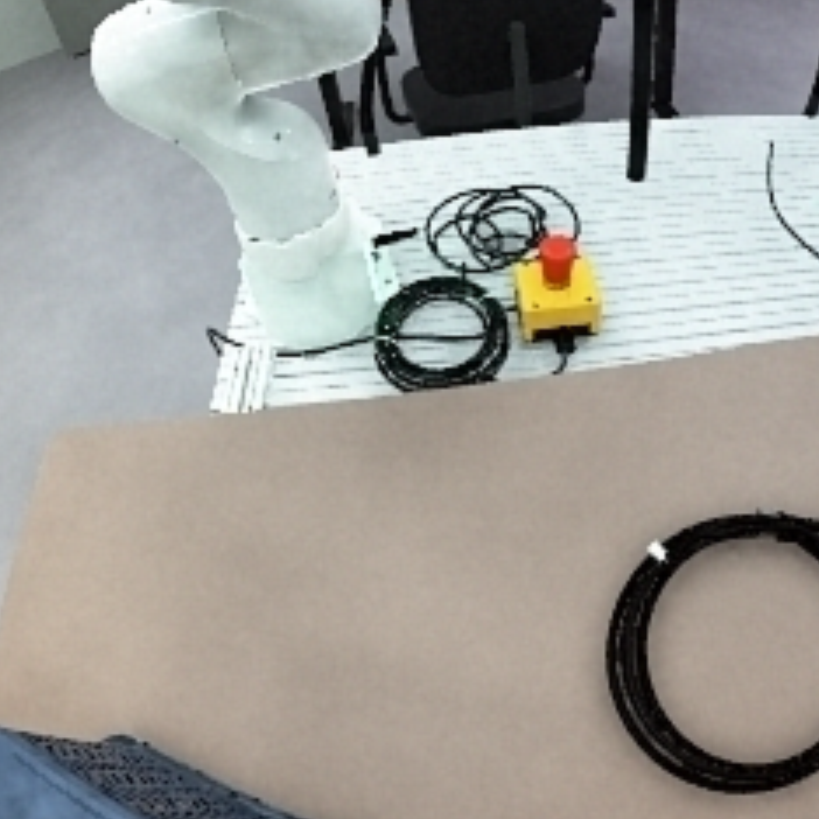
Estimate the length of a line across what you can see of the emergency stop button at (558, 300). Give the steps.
Actual size: about 11.6 cm
Edges: (558, 235), (558, 353)
Size in pixels = 353 - 235 = 118 px
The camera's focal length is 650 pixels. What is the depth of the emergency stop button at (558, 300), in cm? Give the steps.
Depth = focal length * actual size / size in pixels = 650 * 11.6 / 118 = 63.9 cm
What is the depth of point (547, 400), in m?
0.454
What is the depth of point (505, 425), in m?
0.446
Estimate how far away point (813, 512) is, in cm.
35.2
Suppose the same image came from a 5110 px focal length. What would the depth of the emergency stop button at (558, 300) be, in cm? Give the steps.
Depth = focal length * actual size / size in pixels = 5110 * 11.6 / 118 = 502.3 cm
